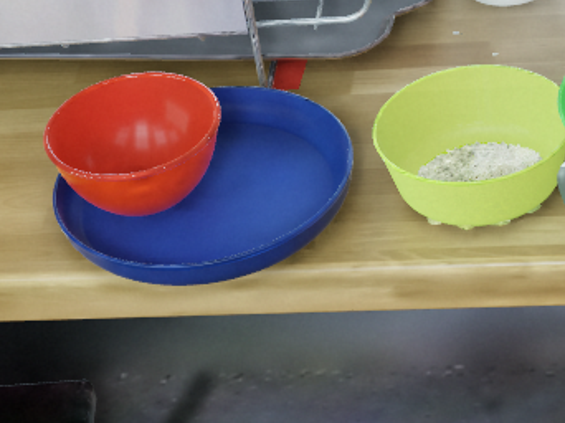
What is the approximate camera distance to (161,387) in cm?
233.6

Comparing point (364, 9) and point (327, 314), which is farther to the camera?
point (327, 314)

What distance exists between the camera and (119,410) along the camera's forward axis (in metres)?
2.319

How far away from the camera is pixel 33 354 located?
7.881 feet

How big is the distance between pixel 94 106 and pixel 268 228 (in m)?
0.143

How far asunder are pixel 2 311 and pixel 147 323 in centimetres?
90.7

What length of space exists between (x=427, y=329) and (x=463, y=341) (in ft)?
0.131

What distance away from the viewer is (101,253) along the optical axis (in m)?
1.459

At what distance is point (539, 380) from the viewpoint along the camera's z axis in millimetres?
2267

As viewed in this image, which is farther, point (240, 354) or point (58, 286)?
point (240, 354)

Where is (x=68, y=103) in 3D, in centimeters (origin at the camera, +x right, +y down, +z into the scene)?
(-13.2, -6.7, 153.2)

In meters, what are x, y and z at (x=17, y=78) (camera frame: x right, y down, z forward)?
(-0.178, -0.089, 1.666)

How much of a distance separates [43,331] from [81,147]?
2.979ft

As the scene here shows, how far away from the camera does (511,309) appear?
92.59 inches

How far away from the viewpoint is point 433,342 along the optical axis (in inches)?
91.74

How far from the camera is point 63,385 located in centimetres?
231.1

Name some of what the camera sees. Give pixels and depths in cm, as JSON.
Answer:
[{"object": "red bowl", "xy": [118, 136], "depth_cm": 155.4}, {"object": "yellow bowl", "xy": [436, 108], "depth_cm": 152.4}, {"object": "dish rack", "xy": [10, 7], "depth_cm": 157.6}]

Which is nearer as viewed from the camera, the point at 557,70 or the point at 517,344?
the point at 557,70
